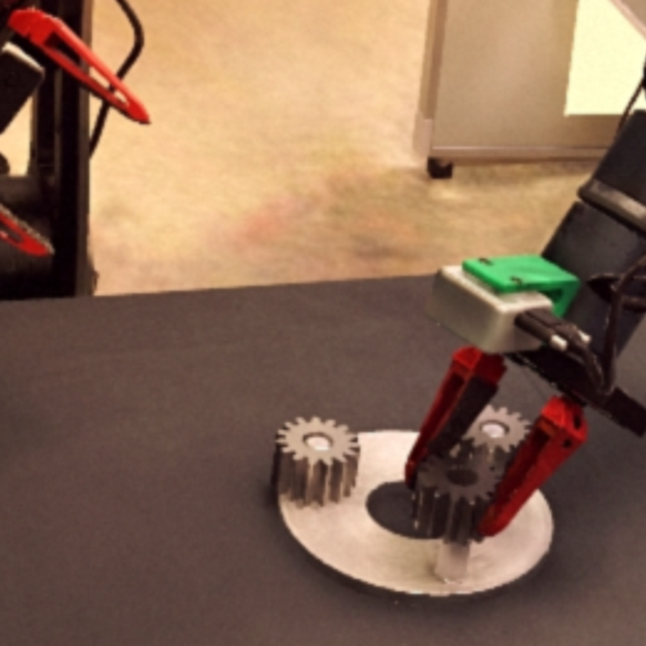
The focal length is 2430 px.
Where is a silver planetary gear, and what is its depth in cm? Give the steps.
Position in the image: (463, 478)
Edges: (441, 536), (465, 454)
Apparent size = √((465 - 441)² + (536 - 454)²) = 85 px
True size ≈ 4.1 cm
Distance = focal length × true size / apparent size = 2430 × 4.1 / 85 = 117.2 cm
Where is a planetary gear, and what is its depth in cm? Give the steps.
Position in the image: (324, 485)
Edges: (273, 457), (357, 468)
Apparent size = √((357 - 273)² + (468 - 457)²) = 85 px
True size ≈ 4.2 cm
Distance = focal length × true size / apparent size = 2430 × 4.2 / 85 = 120.1 cm
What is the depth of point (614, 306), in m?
1.00
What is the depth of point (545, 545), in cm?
119.6
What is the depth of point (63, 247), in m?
1.64
